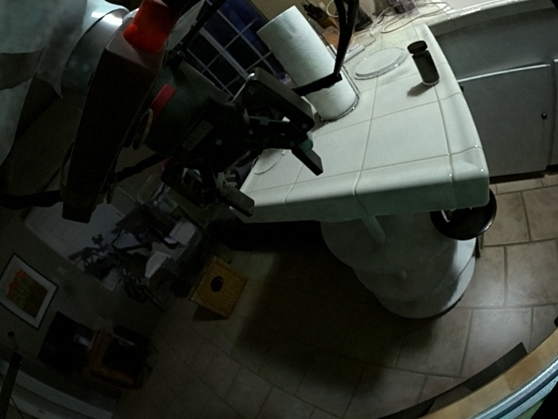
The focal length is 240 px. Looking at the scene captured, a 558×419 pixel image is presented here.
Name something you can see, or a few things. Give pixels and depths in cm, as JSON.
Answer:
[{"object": "clear water bottle", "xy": [410, 6], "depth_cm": 67.4}, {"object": "dark spice jar", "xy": [424, 65], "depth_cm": 35.5}, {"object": "clear round disc", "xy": [382, 65], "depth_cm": 55.2}, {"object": "white paper towel roll", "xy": [295, 38], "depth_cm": 42.5}]

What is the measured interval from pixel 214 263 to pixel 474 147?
5.467 feet

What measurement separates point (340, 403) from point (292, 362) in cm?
38.1

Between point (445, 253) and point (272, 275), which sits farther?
point (272, 275)

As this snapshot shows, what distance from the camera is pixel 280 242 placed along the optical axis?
1.86 m

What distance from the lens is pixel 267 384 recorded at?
44.68 inches

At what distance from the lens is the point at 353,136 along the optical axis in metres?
0.46

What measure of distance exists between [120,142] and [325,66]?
0.52m

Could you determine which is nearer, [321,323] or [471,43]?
[471,43]

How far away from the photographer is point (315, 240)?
1598mm

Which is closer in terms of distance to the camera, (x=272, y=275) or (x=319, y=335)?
(x=319, y=335)

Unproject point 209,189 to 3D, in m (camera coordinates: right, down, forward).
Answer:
(-0.067, -0.019, 0.222)

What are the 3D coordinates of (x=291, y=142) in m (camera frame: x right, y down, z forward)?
(0.010, -0.052, 0.180)

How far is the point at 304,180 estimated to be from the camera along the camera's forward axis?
480 millimetres

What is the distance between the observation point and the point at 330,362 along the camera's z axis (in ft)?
3.39

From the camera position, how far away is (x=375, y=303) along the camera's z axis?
110.3cm

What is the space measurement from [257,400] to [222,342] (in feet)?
1.89

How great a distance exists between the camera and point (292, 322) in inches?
52.93
